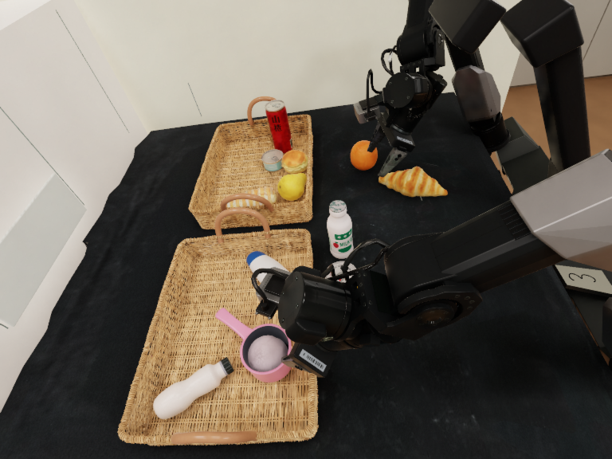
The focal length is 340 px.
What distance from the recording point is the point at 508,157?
0.949m

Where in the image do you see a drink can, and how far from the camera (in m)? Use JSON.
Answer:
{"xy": [280, 124], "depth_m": 0.918}

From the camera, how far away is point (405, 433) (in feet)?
1.651

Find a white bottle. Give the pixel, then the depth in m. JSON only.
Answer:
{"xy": [170, 406], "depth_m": 0.529}

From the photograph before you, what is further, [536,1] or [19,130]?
[19,130]

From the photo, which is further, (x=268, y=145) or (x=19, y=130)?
(x=268, y=145)

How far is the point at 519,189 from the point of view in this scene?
884 mm

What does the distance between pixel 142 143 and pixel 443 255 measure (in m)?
1.140

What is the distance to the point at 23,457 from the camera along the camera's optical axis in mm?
554

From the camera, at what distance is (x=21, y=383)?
2.098 feet

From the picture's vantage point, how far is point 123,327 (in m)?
0.691

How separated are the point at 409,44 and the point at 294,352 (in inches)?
22.06

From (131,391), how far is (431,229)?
635 millimetres

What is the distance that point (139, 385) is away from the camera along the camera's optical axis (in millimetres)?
547

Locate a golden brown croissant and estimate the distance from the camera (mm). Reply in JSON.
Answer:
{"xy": [423, 186], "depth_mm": 796}

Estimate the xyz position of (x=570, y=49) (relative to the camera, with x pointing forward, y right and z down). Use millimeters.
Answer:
(438, 338, -230)

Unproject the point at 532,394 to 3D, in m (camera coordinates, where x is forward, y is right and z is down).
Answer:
(0.514, 0.340, 0.247)

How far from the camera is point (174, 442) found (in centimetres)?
43.2

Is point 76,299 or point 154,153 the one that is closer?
point 76,299

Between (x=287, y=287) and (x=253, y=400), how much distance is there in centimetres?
31.0

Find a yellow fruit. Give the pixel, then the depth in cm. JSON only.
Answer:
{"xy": [294, 184], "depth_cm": 80.4}
